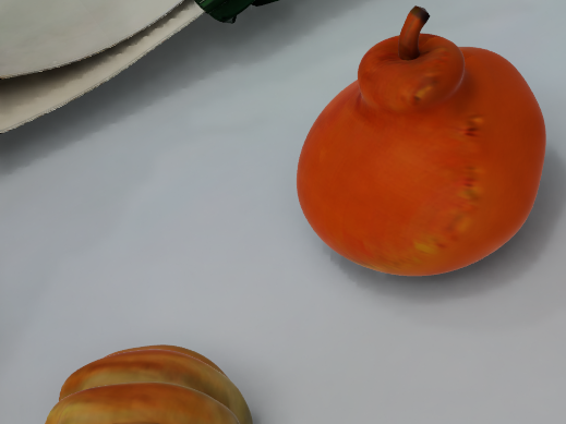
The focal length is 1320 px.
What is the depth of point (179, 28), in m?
0.55
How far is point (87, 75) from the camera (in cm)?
55.4
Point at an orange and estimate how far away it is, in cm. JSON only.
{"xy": [437, 167], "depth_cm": 43.3}
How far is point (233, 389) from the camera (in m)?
0.42
